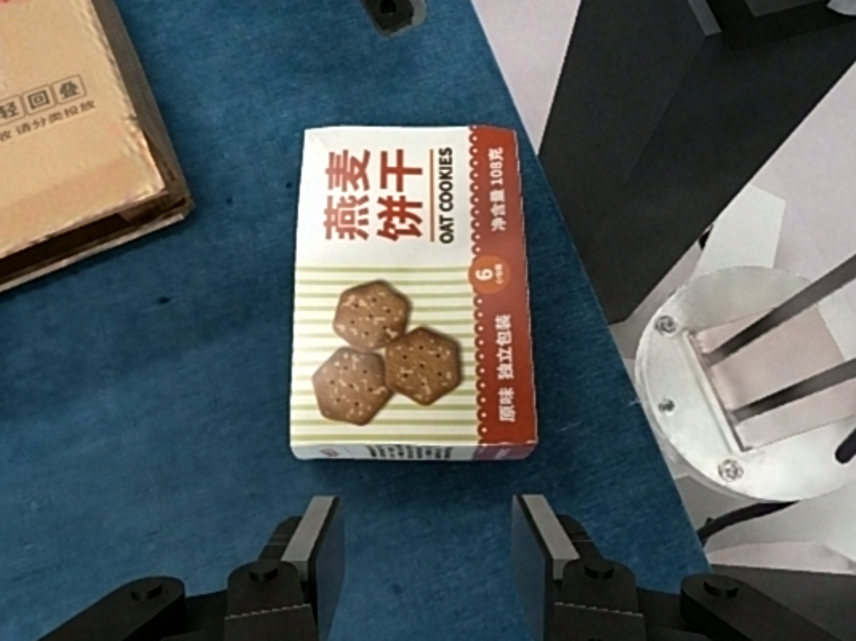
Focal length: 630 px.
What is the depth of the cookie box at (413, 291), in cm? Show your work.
Real size ≈ 15.2 cm
Endpoints: (413, 128), (413, 459)
Size in pixels = 459 − 128 = 331 px
Depth = focal length × real size / size in pixels = 630 × 15.2 / 331 = 28.9 cm
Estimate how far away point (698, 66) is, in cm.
39.0
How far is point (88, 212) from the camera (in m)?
0.258
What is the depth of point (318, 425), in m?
0.253
